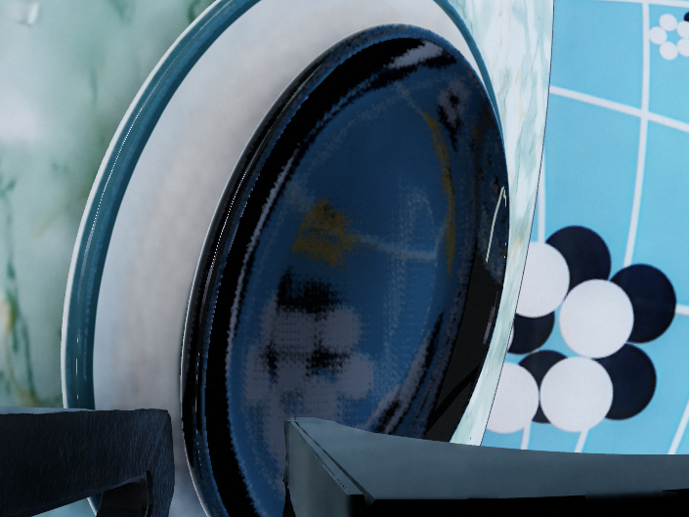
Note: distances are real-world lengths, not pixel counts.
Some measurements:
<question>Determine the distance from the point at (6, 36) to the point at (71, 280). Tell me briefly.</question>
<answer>About 4.1 centimetres, straight-line.</answer>
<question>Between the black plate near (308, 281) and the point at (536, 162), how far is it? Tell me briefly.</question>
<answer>approx 23.6 centimetres</answer>
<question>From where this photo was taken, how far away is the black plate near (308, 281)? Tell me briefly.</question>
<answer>Depth: 11.8 centimetres.</answer>
